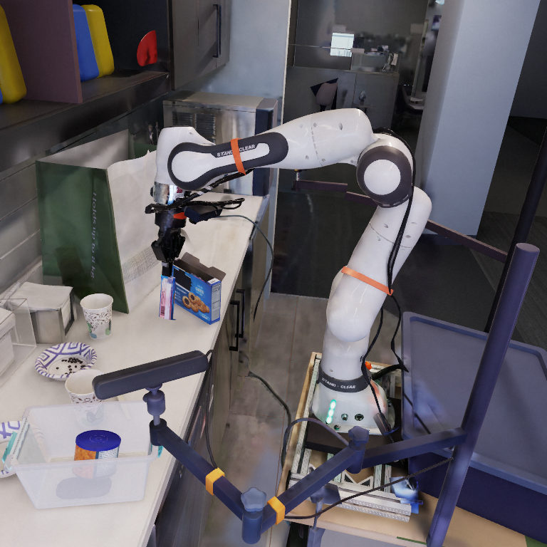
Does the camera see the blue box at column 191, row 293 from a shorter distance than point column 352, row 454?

No.

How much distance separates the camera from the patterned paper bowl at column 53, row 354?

1.36 m.

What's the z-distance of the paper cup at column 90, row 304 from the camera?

1.47 m.

